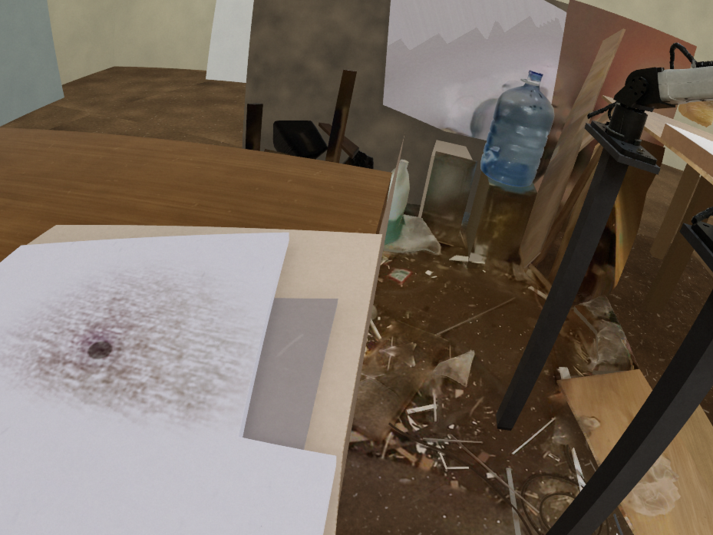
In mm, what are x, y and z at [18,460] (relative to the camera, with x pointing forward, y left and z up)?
(117, 104, -55)

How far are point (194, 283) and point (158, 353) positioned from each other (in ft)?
0.144

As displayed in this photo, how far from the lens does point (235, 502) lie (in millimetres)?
120

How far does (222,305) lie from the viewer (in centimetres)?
19.2

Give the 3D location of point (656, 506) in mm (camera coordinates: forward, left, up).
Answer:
(883, -681, -543)

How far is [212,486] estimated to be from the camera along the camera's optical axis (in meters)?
0.124

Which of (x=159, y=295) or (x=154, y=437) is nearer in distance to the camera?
(x=154, y=437)

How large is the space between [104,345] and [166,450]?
55 mm

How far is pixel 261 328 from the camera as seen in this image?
0.183 m

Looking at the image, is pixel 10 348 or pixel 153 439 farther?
pixel 10 348

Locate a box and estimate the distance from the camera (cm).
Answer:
(445, 199), 192.1 cm

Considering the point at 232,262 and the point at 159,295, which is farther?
the point at 232,262

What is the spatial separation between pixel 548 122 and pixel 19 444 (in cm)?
175.6

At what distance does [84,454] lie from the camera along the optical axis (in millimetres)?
124

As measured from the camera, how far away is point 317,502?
0.124m

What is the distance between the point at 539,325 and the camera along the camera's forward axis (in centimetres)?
101.0

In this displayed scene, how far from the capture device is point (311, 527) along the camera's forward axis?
0.383ft

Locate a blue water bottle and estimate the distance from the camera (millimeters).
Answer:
(516, 130), 1607 millimeters

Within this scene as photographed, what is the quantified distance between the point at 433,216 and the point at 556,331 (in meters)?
1.048
